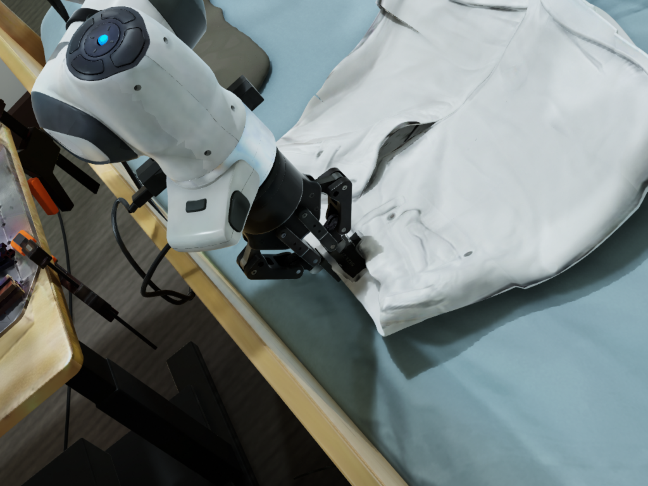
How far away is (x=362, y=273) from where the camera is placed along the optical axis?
3.622 ft

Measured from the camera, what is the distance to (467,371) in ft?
3.338

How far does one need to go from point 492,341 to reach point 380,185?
224 mm

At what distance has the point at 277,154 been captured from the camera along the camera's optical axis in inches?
39.25

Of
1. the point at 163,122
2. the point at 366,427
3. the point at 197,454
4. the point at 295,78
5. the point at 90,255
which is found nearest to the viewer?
the point at 163,122

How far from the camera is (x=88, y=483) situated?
2180 millimetres

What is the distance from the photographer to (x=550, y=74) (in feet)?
3.639

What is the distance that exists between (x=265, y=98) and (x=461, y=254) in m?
0.439

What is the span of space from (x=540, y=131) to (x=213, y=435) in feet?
3.953

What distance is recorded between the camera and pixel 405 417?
40.23 inches

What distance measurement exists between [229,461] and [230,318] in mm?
1172

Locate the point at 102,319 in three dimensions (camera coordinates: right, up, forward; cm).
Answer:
(-50.4, -17.3, 265.8)

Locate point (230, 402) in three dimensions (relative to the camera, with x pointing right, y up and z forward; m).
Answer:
(-0.185, -0.316, 2.315)

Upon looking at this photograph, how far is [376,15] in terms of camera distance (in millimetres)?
1382

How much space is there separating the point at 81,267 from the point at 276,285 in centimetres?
167.8

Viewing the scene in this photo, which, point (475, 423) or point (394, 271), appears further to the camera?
point (394, 271)

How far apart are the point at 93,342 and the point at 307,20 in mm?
1378

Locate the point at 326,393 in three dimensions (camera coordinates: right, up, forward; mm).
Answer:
(3, -143, 1113)

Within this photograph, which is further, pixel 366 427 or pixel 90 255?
pixel 90 255

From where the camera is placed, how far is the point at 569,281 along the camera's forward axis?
1.036 m

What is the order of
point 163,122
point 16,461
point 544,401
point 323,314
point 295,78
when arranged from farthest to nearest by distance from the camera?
1. point 16,461
2. point 295,78
3. point 323,314
4. point 544,401
5. point 163,122

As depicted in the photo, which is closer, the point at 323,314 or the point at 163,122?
the point at 163,122

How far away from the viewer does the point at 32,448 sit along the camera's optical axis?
2557mm
